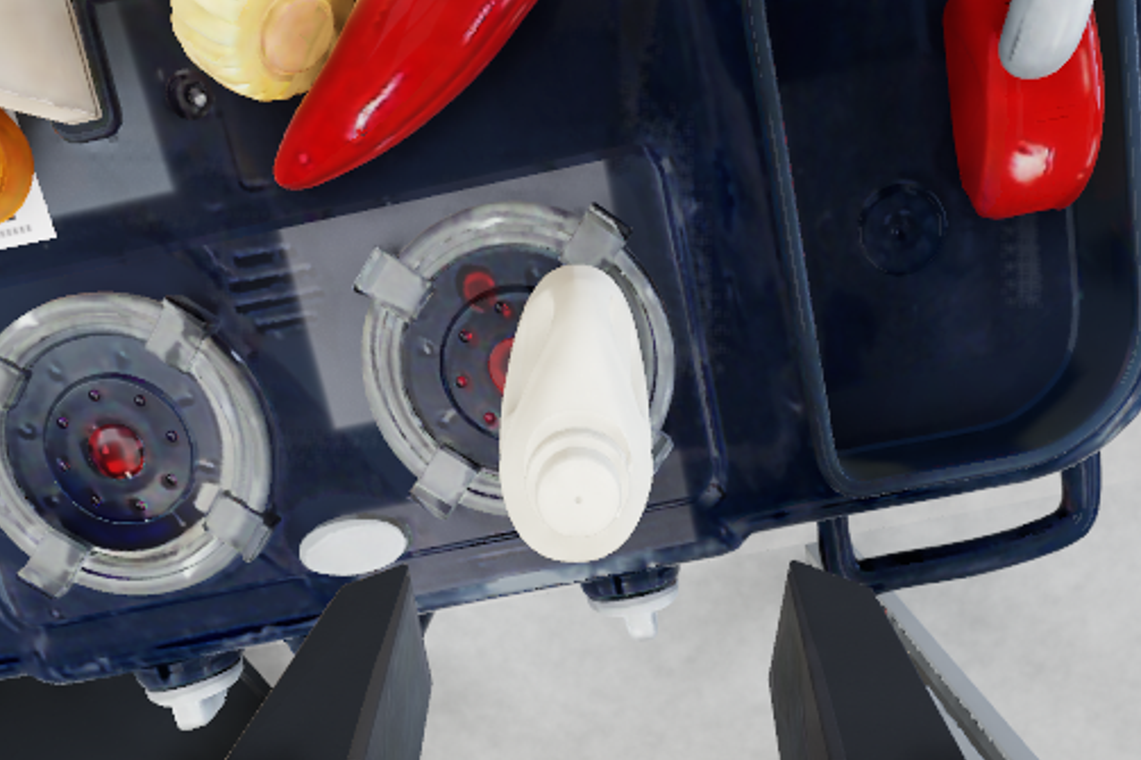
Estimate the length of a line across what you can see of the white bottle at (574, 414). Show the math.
Actual span ≈ 2.9 cm
Edges: (501, 414), (648, 414)
Span in pixels = 648 − 501 = 147 px
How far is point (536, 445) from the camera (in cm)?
15.1
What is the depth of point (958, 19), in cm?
23.2
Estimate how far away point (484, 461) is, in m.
0.243
